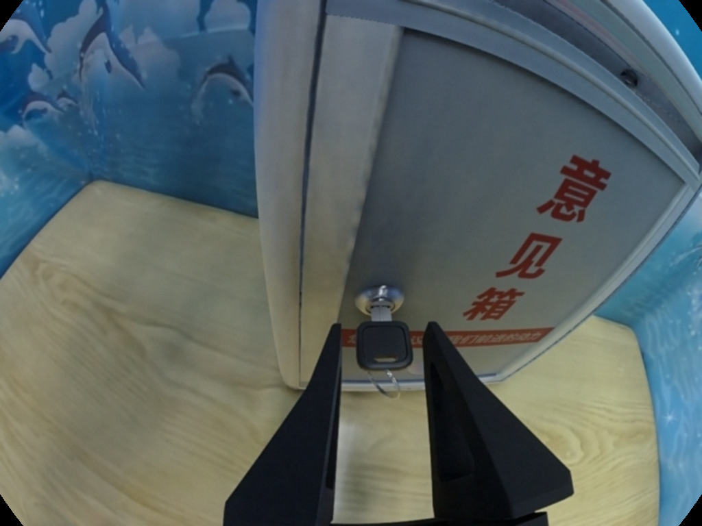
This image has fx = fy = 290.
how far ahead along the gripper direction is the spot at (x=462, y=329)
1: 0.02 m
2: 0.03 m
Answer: 1
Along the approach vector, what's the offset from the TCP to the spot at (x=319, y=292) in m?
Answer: 0.01 m.
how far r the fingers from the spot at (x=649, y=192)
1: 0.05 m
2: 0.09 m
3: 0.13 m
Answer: 3
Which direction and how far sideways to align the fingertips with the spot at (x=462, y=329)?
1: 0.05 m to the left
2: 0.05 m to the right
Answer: 2
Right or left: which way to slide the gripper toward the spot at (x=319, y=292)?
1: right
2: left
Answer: 2
